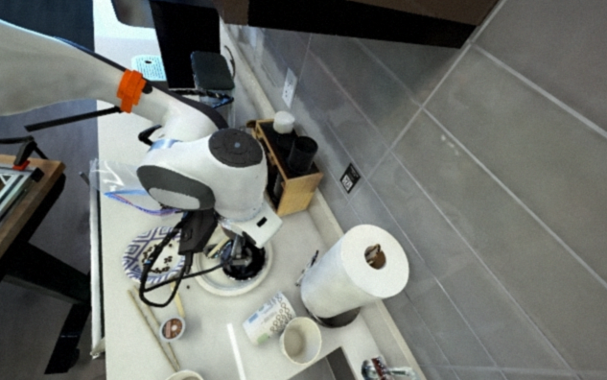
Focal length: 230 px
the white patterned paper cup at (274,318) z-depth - 540 mm.
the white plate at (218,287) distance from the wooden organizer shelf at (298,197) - 338 mm.
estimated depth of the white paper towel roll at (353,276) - 384 mm.
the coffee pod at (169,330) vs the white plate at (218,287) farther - The white plate.
